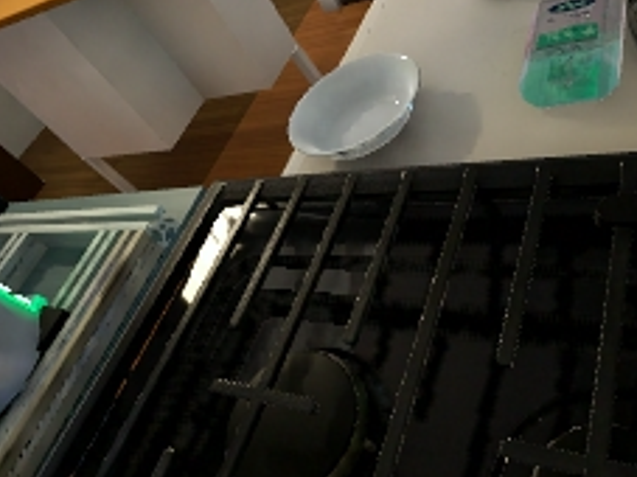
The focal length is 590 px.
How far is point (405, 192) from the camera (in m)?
0.43
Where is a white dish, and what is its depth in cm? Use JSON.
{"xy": [357, 102], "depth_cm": 59.6}
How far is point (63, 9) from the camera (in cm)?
185.4
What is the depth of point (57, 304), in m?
0.67
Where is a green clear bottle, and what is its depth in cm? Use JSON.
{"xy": [565, 49], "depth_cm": 44.6}
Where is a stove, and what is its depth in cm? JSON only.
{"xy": [531, 180], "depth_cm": 39.0}
